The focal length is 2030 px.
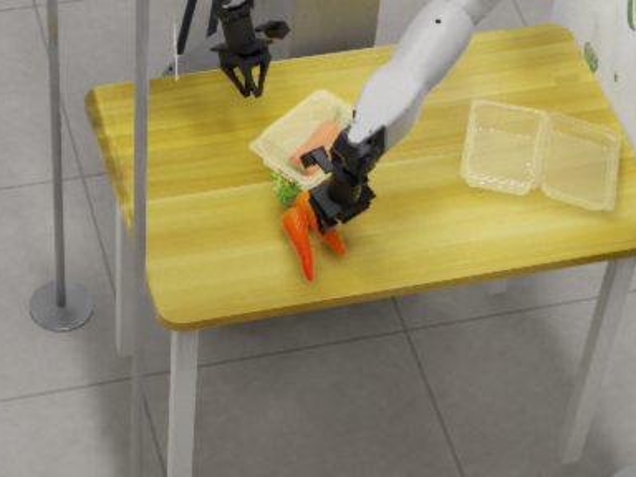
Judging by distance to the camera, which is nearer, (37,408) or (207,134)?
(207,134)

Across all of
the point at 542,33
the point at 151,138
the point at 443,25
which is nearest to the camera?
the point at 443,25

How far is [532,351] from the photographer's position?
14.598 feet

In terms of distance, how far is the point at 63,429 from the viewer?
421.6cm

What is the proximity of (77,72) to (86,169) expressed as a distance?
0.329 meters

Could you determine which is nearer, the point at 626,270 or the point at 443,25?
the point at 443,25

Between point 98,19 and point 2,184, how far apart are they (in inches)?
23.92

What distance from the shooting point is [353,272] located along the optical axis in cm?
358.1

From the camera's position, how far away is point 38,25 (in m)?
5.028

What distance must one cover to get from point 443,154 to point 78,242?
1103 millimetres

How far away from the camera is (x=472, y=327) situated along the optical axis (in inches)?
176.53

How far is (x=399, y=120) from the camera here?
11.250ft

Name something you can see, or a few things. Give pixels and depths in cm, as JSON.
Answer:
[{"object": "clear plastic box", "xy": [491, 153], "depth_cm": 380.2}, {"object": "red-orange carrot", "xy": [297, 229], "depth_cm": 358.9}]

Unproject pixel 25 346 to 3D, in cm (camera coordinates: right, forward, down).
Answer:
(-62.8, 435.4, 23.3)

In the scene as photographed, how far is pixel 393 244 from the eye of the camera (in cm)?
363.3

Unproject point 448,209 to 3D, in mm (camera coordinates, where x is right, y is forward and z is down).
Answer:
(237, 3700, -53)

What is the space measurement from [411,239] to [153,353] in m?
0.926

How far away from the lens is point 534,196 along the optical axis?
12.263ft
